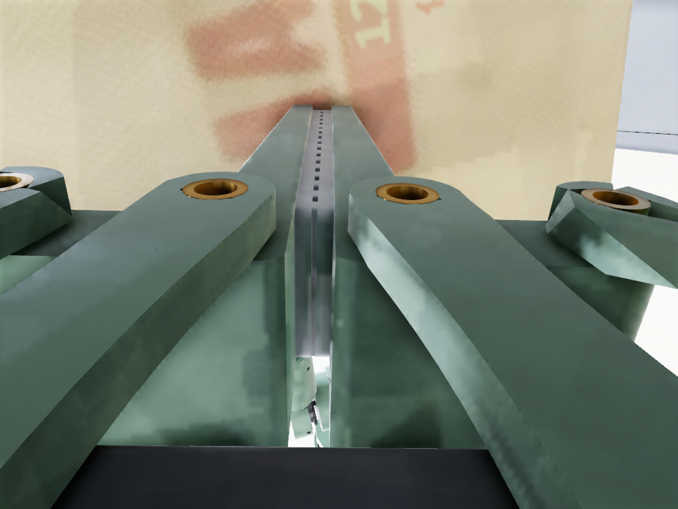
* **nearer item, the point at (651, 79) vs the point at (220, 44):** The point at (220, 44)
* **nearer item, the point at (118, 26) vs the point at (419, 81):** The point at (118, 26)
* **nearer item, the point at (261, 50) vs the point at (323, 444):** The point at (261, 50)
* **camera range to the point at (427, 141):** 0.131 m
